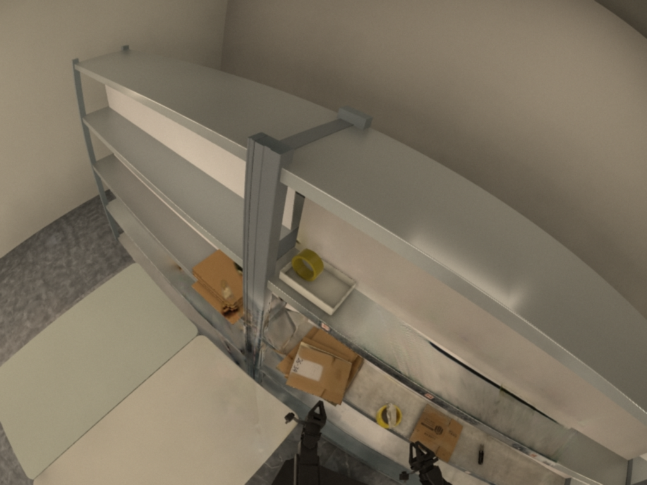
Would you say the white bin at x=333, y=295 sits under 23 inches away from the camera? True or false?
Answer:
False
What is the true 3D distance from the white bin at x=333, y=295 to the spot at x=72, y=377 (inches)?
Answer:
49.3 inches
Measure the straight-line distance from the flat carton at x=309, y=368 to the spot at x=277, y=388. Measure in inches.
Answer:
34.2 inches
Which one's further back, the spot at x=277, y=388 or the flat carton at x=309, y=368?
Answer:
The spot at x=277, y=388
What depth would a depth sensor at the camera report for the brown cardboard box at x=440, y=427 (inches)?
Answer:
38.2 inches
